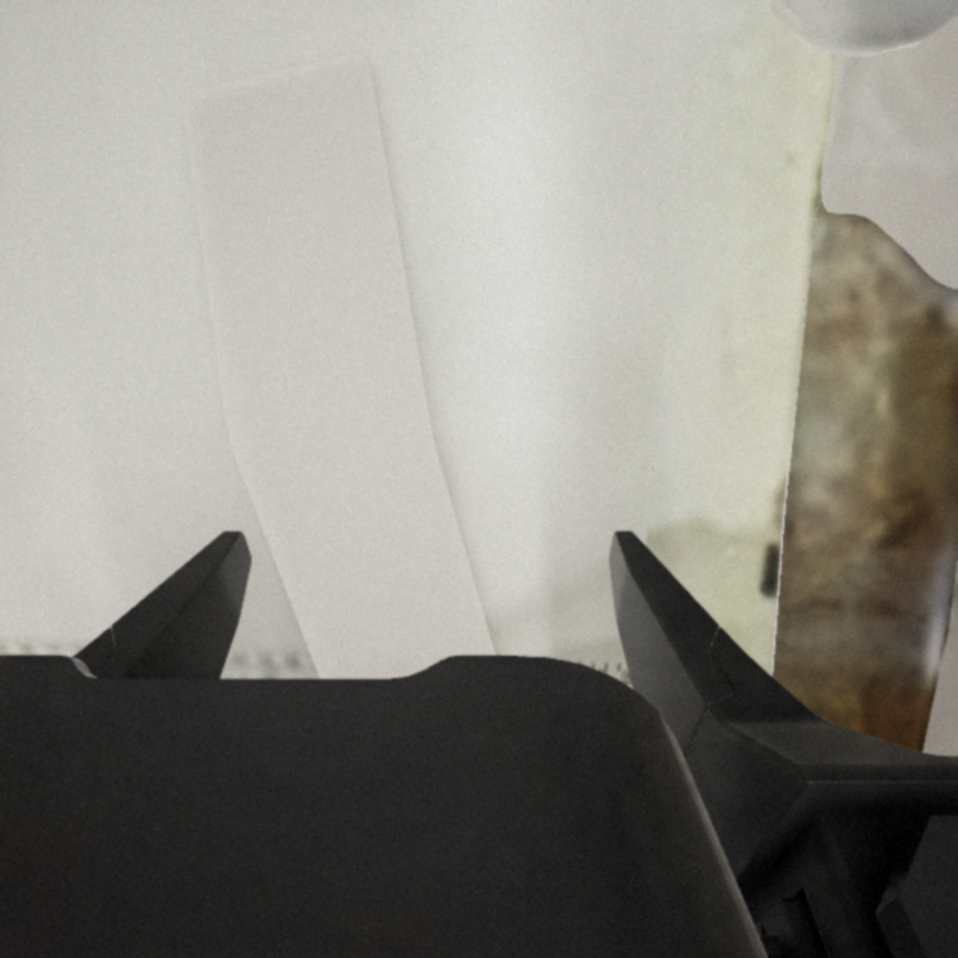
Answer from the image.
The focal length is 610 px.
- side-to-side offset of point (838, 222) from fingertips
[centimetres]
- From here, 14 centimetres right.
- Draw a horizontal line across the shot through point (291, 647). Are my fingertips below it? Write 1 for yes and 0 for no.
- 0.
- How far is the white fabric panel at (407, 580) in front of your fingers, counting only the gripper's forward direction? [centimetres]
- Looks like 5 centimetres.
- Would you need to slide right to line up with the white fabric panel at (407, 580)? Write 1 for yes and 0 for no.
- 0
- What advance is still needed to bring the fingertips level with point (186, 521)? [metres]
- About 0.06 metres along the axis.
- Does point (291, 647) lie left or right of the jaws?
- I'm going with left.
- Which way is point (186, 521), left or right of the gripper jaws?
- Pretty sure it's left.
